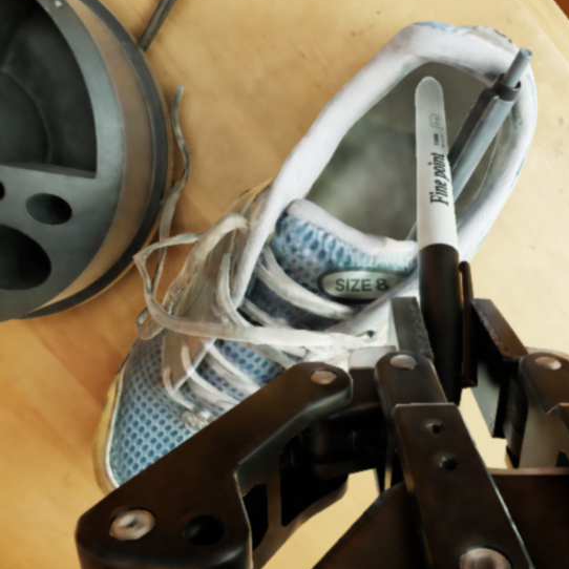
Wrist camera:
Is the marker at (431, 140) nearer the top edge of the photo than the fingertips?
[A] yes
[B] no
A
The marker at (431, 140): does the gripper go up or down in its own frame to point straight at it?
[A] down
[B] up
B
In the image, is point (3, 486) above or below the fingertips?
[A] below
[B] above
A
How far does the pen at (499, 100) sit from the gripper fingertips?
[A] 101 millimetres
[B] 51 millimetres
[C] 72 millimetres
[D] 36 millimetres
C
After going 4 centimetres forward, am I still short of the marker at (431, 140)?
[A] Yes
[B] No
A
